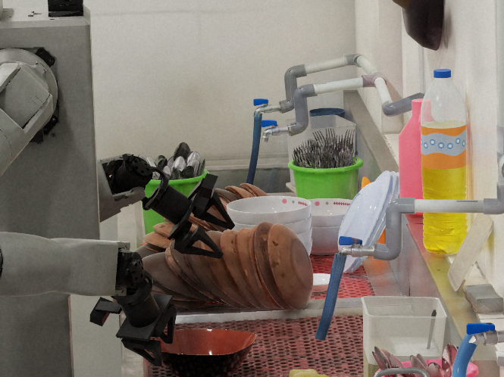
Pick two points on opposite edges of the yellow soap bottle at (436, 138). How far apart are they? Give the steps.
Physical size ~ 8.4 cm
Endpoints: (420, 138), (466, 138)
Apparent size = 466 - 420 = 46 px
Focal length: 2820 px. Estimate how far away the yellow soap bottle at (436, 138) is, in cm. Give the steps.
Depth = focal length * physical size / apparent size = 2820 * 8.4 / 46 = 515.0 cm
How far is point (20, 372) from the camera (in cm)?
501.5
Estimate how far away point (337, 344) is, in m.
5.213
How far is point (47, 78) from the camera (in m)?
4.865
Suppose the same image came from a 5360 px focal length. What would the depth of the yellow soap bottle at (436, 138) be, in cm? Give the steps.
Depth = focal length * physical size / apparent size = 5360 * 8.4 / 46 = 978.8 cm
